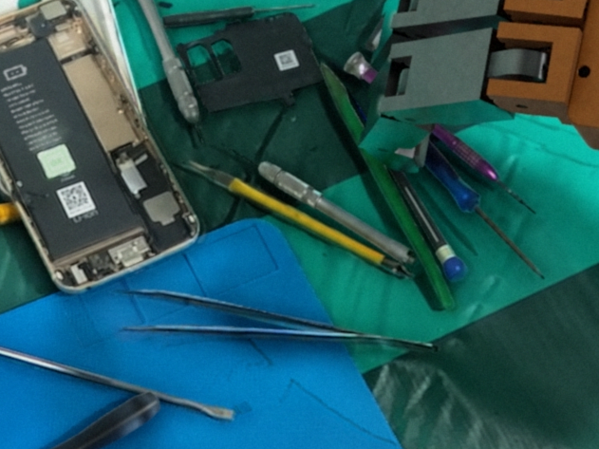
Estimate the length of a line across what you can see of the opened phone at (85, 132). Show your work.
Real size ≈ 7.4 cm
Opposite edges: (0, 176), (135, 107)
Apparent size = sqrt((135 - 0)^2 + (176 - 107)^2) = 152 px
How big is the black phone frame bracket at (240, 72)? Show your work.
Real size ≈ 6.4 cm
Opposite edges: (196, 91), (312, 43)
Apparent size = sqrt((312 - 196)^2 + (91 - 43)^2) = 126 px
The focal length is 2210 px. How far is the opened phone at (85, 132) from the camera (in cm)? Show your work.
Depth = focal length * real size / apparent size = 2210 * 7.4 / 152 = 107.6 cm
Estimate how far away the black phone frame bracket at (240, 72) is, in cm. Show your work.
Depth = focal length * real size / apparent size = 2210 * 6.4 / 126 = 112.3 cm
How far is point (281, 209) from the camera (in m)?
1.038
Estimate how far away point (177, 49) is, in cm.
109.1
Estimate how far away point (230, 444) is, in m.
0.971
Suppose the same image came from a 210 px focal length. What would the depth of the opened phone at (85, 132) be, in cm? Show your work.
Depth = focal length * real size / apparent size = 210 * 7.4 / 152 = 10.2 cm
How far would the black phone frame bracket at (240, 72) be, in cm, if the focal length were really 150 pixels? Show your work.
Depth = focal length * real size / apparent size = 150 * 6.4 / 126 = 7.6 cm
